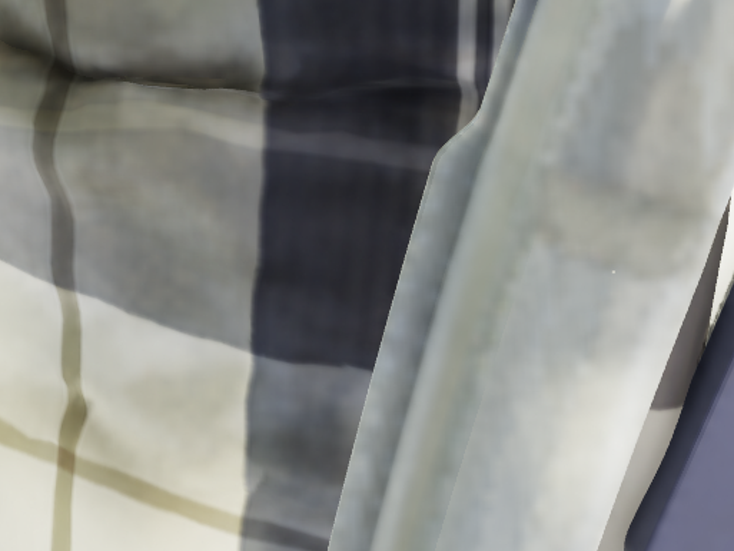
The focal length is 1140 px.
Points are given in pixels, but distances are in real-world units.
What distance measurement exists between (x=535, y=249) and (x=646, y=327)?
0.014 metres

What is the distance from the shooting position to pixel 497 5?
344mm

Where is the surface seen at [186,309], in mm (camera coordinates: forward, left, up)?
(399, 62, -12)

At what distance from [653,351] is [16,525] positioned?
0.405 meters

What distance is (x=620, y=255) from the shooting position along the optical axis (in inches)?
4.38

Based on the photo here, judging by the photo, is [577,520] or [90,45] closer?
[577,520]

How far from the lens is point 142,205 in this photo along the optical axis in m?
0.392

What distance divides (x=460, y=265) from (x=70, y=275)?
1.016 ft

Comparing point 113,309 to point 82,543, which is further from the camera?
point 82,543

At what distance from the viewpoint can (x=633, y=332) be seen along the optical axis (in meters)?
0.114

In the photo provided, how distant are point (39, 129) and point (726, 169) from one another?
31.7cm

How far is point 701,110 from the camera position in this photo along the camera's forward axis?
111mm

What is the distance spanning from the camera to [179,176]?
14.78 inches

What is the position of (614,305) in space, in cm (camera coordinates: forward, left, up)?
(11.2, -2.4, -0.3)

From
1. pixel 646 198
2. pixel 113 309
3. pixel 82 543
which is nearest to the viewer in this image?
pixel 646 198

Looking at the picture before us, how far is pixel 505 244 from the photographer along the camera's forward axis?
0.117 metres

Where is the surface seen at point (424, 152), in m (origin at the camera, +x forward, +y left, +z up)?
(0.369, -0.019, 0.040)

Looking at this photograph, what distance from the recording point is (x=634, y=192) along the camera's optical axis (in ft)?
0.372

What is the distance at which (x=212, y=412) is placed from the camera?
402 millimetres

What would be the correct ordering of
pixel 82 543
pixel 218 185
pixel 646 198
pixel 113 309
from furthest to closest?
pixel 82 543
pixel 113 309
pixel 218 185
pixel 646 198

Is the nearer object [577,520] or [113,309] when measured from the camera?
[577,520]

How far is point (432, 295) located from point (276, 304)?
247 millimetres

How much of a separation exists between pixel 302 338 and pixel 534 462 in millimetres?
270
